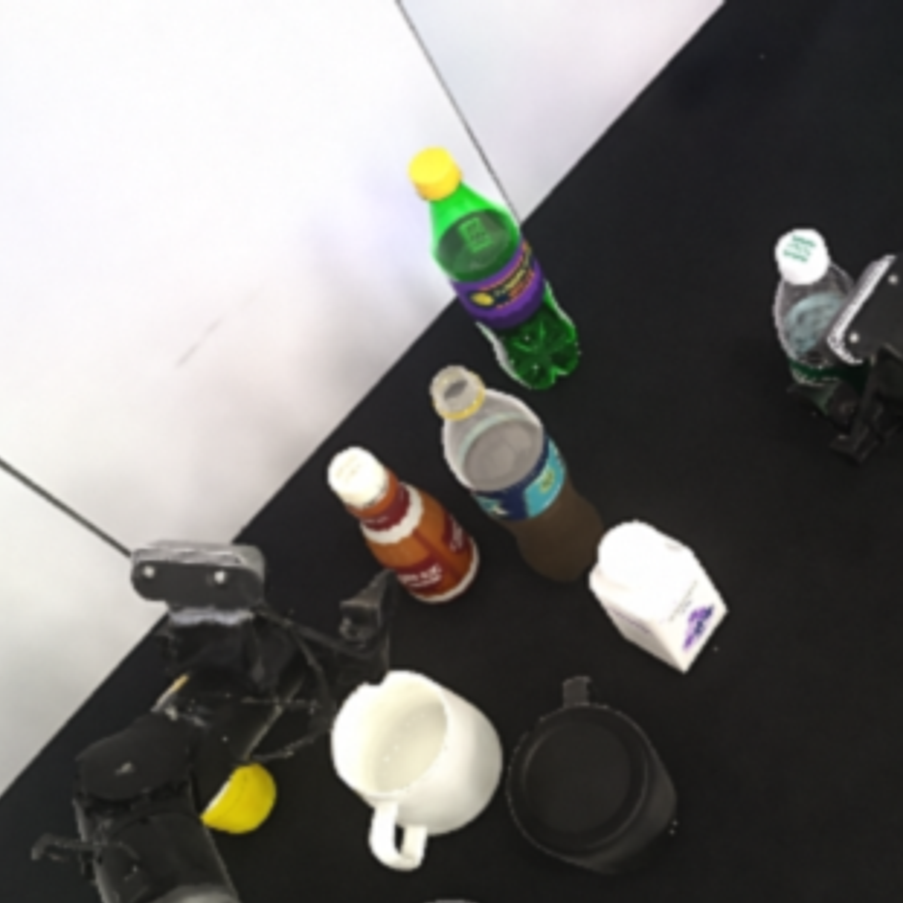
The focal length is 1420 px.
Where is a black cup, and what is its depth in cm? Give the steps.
Pixel: (570, 808)
Opposite edges: (528, 730), (658, 853)
Size in the image = sqrt((658 - 528)**2 + (853 - 730)**2) = 179 px
Real size ~ 11.7 cm
Distance from the camera = focal length * real size / size in the image = 1420 * 11.7 / 179 = 92.8 cm
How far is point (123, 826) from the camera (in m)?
0.692
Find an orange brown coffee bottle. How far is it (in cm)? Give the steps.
Pixel: (402, 538)
Opposite edges: (373, 551), (429, 495)
Size in the image = sqrt((429 - 373)**2 + (551 - 495)**2) = 79 px
Real size ~ 5.4 cm
Distance from the camera = focal length * real size / size in the image = 1420 * 5.4 / 79 = 97.1 cm
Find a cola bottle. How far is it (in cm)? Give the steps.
Pixel: (561, 550)
Opposite edges: (476, 498), (551, 442)
Size in the image = sqrt((551 - 476)**2 + (498 - 442)**2) = 94 px
Real size ~ 5.9 cm
Distance from the camera = focal length * real size / size in the image = 1420 * 5.9 / 94 = 89.1 cm
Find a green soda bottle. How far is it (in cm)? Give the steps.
Pixel: (503, 256)
Opposite edges: (452, 287), (527, 244)
Size in the image = sqrt((527 - 452)**2 + (287 - 244)**2) = 86 px
Real size ~ 6.1 cm
Distance from the camera = focal length * real size / size in the image = 1420 * 6.1 / 86 = 100.7 cm
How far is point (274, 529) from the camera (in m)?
1.120
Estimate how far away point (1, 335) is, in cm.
87.5
